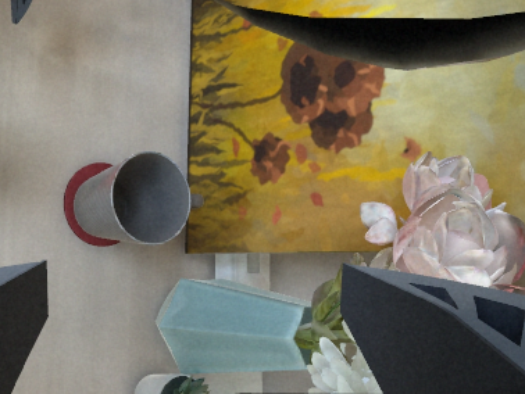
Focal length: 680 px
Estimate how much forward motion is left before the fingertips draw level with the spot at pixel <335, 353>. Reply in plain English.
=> Looks like 293mm.
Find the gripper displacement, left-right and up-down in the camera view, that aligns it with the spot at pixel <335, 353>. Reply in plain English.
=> 109mm to the right and 162mm down.
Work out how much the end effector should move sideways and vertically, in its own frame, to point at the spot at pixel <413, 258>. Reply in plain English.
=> The gripper should go 151mm to the right and 91mm down.
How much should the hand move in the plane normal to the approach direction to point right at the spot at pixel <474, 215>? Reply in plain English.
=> Aligning the claw with the spot at pixel <474, 215> in the gripper frame takes 192mm to the right and 67mm down.
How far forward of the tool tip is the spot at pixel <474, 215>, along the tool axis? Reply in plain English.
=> 291mm from the fingertips.
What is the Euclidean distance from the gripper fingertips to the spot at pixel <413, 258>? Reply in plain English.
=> I'd put it at 330mm.
